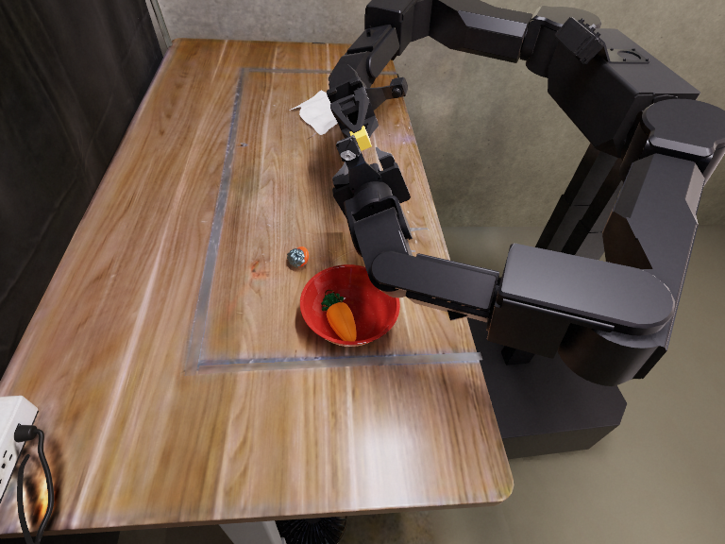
**Question:** What's the camera's distance to the orange toy vegetable at pixel [332, 306] in cm? Leave out the unit.
**Answer:** 72.2

**Question:** Which is farther from the spot the photo was taken from, the white power outlet box at pixel [16, 407] or point [232, 15]?
**Answer:** point [232, 15]

**Question:** Does the gap between the lens and point [1, 311] exceed 200 centimeters?
**Answer:** no

**Question:** What's the length of the vector from the white power outlet box at pixel [16, 407] to the orange toy vegetable at pixel [332, 306] in cm? Leave out the unit.
**Answer:** 44.9

**Question:** What distance separates point [418, 419] from the camera in cm? Leave out the unit.
**Answer:** 64.9

